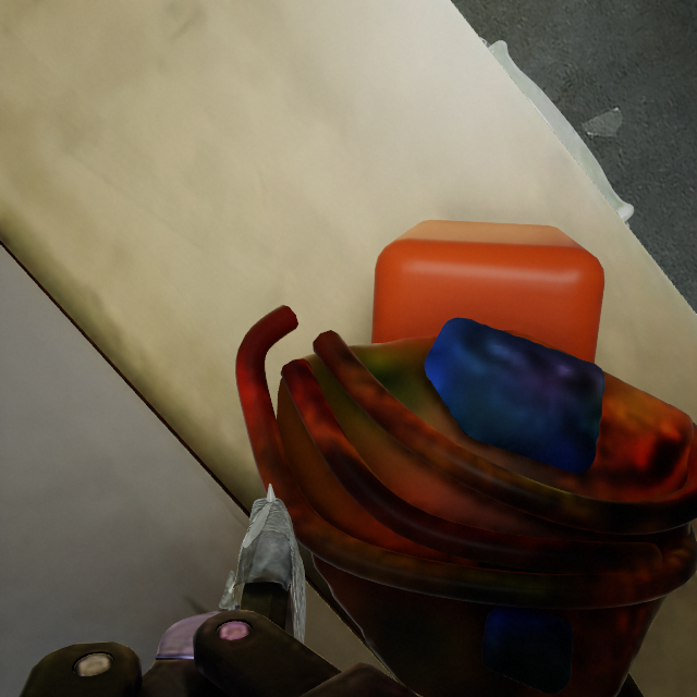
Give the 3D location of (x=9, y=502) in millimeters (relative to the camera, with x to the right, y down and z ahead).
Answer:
(-83, 38, 185)

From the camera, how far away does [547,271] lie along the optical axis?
17.6 centimetres

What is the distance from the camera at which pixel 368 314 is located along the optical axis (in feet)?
0.944

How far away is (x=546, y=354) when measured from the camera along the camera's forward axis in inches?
6.14

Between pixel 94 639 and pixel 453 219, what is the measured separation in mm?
179

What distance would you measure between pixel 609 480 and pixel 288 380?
70mm

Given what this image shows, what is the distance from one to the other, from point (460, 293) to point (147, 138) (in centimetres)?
16.2

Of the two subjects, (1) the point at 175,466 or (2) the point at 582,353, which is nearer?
(2) the point at 582,353

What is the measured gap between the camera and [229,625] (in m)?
0.108

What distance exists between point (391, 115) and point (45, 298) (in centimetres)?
13.6

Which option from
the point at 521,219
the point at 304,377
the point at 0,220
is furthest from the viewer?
the point at 0,220

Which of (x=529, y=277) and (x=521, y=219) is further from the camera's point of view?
(x=521, y=219)

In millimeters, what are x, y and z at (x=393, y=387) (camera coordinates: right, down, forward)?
(10, 8, 161)

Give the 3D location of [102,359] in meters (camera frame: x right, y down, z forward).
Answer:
(-0.084, 0.004, 0.259)

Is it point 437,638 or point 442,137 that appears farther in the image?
point 442,137

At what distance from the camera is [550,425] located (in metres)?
0.151

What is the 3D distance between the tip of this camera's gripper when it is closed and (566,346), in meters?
0.046

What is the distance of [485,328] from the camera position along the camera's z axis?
0.157 m

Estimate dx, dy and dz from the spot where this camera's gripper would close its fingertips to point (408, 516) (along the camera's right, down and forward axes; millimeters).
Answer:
(-21, -7, -19)

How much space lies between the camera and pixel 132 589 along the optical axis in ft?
0.648

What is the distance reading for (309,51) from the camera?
0.270 metres

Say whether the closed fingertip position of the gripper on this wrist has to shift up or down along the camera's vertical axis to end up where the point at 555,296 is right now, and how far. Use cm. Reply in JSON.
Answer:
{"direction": "up", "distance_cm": 5.2}

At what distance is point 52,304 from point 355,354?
0.452ft

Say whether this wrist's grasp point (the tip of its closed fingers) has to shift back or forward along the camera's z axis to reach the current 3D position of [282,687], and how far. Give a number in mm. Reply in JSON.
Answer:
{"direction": "back", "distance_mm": 72}

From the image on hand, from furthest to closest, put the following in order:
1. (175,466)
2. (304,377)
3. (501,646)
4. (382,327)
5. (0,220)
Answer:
(0,220)
(175,466)
(382,327)
(304,377)
(501,646)

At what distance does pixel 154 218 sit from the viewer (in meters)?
0.294

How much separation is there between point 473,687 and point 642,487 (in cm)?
5.3
